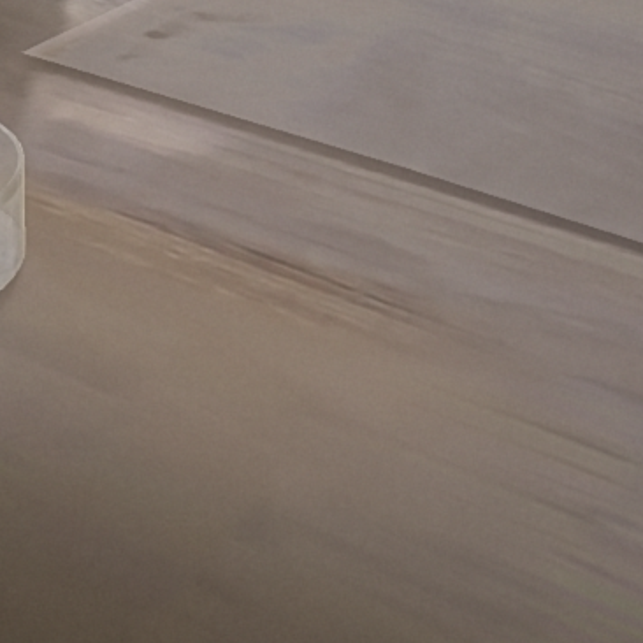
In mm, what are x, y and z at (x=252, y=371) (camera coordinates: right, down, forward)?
(-8, 6, 158)

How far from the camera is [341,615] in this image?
12.7 centimetres

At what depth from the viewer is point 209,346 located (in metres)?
0.16

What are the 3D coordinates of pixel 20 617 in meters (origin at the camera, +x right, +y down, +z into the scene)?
(-0.028, 0.028, 0.124)

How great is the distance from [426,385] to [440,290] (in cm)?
2.2

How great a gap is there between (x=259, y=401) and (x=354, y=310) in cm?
2.3

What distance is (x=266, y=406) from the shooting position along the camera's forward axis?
0.15 meters

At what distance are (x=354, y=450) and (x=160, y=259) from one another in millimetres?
46

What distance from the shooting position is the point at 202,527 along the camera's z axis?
135 millimetres

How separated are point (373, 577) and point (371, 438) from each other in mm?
21

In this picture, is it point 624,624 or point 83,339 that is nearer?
point 624,624

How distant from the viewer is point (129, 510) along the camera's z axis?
0.449 ft

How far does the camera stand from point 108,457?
0.470ft

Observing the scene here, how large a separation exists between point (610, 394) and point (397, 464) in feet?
0.10

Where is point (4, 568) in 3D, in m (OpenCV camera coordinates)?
(-0.031, 0.024, 0.129)

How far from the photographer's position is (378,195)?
19.7cm

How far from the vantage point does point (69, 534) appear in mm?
133

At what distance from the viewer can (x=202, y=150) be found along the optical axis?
0.674 ft

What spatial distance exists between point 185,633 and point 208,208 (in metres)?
0.08
